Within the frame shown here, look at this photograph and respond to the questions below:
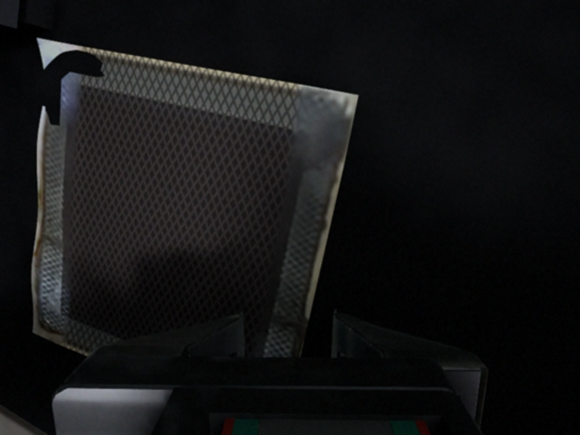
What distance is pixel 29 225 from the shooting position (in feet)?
0.66

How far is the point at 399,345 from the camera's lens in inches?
3.32

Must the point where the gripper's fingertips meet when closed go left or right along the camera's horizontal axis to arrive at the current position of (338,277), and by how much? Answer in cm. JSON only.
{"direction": "right", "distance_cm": 2.0}

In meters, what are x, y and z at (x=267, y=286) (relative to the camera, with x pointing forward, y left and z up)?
(0.166, 0.009, -0.028)

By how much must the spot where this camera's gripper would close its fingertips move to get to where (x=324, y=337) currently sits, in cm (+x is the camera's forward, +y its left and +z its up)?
(1.1, -1.5, -0.7)

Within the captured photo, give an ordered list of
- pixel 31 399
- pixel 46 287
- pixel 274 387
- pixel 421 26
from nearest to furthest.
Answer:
pixel 274 387 → pixel 421 26 → pixel 46 287 → pixel 31 399

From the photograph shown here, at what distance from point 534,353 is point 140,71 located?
18.3 cm

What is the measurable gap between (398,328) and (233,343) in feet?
0.21

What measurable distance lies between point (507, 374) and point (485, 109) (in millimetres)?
93

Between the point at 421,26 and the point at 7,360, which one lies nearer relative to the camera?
the point at 421,26

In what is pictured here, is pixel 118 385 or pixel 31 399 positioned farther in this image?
pixel 31 399

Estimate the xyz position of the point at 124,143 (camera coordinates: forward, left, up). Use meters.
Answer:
(0.175, 0.072, 0.032)

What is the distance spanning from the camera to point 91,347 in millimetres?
203

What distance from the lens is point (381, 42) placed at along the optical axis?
5.33 inches

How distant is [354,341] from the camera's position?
0.10 metres

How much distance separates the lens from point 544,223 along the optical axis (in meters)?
0.13

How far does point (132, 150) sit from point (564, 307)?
17.5 cm

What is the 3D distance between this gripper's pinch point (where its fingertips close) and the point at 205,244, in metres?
0.05

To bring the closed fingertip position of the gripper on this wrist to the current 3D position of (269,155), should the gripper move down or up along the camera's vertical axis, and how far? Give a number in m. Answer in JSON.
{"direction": "up", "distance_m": 0.066}

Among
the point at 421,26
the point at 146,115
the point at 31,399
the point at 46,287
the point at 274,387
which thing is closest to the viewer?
the point at 274,387

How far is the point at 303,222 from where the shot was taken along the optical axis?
154mm

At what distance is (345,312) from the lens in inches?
6.21

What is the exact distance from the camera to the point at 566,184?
0.13 metres

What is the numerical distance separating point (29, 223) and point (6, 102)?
0.193ft

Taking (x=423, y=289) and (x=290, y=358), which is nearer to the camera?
(x=290, y=358)

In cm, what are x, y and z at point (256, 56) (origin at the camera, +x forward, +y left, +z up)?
(15.0, 1.3, 6.0)

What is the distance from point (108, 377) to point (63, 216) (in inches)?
5.90
